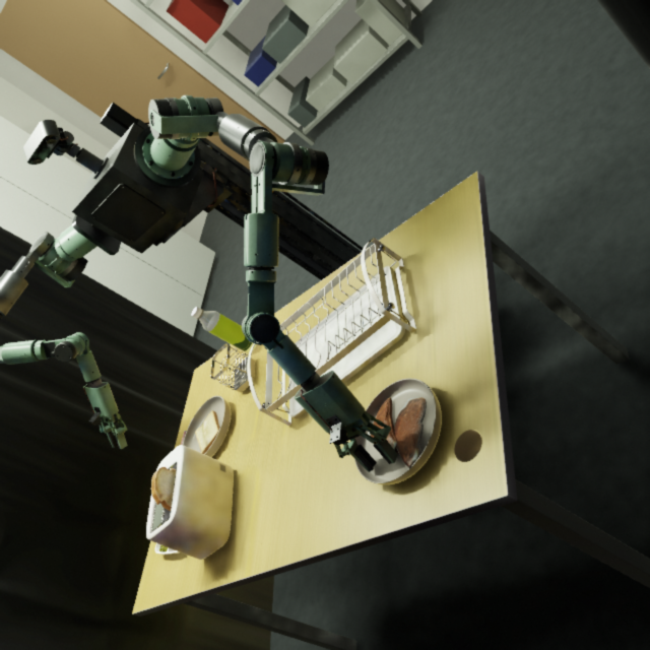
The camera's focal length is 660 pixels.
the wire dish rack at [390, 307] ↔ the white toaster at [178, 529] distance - 0.70 meters
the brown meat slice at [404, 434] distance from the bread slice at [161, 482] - 0.63 meters
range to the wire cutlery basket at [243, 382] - 1.88 meters
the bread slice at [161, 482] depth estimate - 1.53 meters
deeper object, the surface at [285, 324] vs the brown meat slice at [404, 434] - The surface at [285, 324]
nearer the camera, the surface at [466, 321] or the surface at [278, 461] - The surface at [466, 321]
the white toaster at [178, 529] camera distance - 1.49 meters
